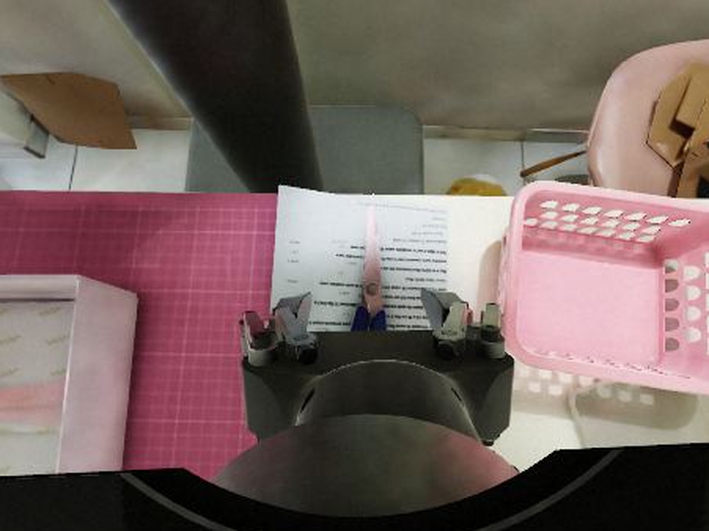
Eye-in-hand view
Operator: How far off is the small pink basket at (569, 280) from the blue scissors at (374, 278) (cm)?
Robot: I'd say 16.1 cm.
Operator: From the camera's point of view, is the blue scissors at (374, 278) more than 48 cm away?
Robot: no
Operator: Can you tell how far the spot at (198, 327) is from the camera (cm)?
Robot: Looks like 29.9 cm.
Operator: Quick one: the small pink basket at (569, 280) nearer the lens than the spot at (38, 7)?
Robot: yes
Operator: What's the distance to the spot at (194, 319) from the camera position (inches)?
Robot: 11.8 in, roughly.
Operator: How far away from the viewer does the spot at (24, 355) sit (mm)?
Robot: Its depth is about 269 mm.
